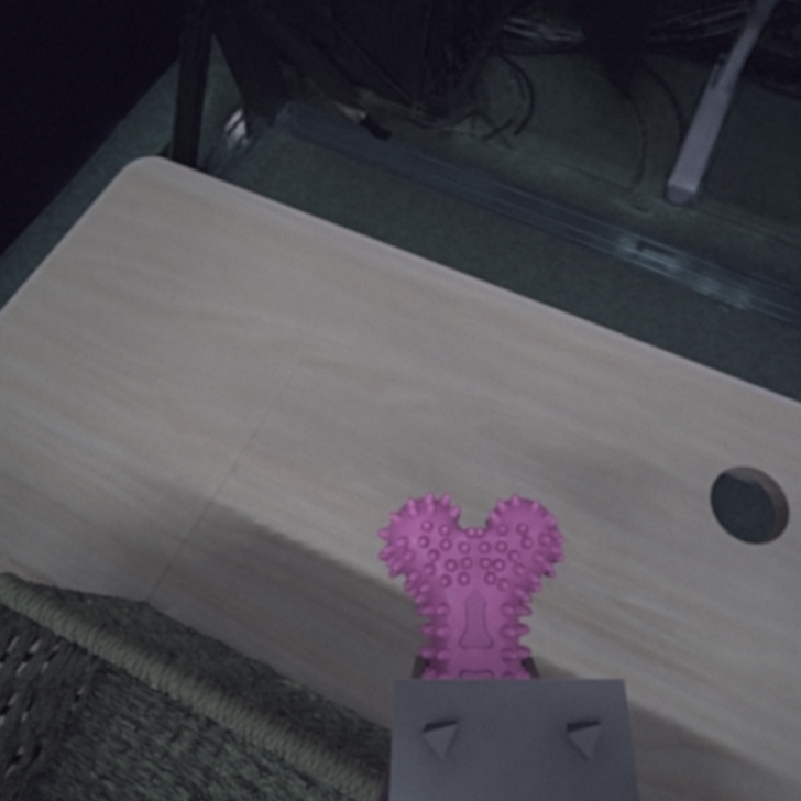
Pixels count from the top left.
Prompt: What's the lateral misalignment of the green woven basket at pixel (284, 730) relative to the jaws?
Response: 7.0 centimetres to the left

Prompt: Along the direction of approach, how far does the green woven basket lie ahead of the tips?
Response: about 3.1 centimetres

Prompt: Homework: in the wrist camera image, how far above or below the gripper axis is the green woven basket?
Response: 3.5 centimetres down

